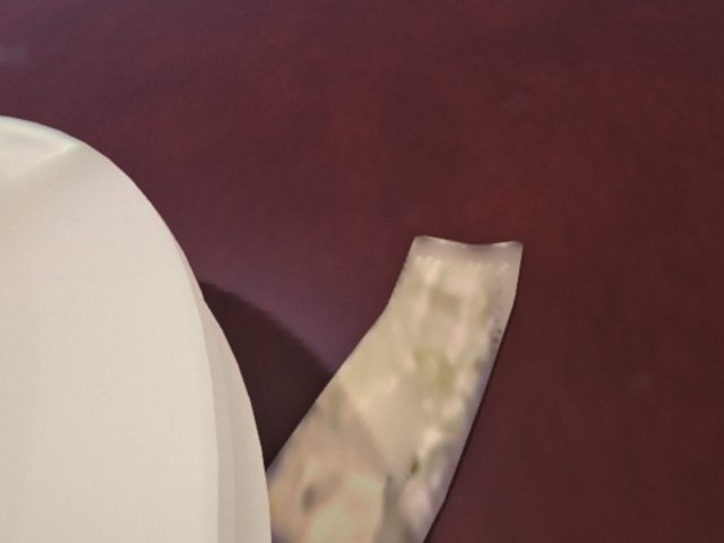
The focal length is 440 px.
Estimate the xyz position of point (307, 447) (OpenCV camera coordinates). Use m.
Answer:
(-0.012, 0.038, 0.096)

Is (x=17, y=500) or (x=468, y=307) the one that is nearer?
(x=17, y=500)

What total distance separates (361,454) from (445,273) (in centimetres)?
5.1

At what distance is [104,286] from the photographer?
64 millimetres

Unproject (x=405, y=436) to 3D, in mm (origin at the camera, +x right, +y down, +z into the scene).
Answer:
(9, 35, 94)

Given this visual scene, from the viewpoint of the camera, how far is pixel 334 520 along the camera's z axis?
0.087m

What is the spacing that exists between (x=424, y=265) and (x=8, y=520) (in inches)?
3.79

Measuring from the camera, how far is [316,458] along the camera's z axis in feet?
0.310

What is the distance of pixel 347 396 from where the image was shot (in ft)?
0.334

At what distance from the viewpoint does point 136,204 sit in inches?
2.93

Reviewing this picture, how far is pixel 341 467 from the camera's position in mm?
92

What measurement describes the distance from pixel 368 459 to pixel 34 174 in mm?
86

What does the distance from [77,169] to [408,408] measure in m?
0.082

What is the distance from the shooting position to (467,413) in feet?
0.318

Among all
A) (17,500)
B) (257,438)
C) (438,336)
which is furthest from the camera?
(438,336)

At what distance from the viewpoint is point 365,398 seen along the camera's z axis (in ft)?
0.329

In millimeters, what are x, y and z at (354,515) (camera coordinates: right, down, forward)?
(-1, 48, 87)

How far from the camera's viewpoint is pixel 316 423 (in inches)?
3.91

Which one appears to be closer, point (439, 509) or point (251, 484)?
point (251, 484)

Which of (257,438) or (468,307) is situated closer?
(257,438)

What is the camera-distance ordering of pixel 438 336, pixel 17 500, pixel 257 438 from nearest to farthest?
1. pixel 17 500
2. pixel 257 438
3. pixel 438 336
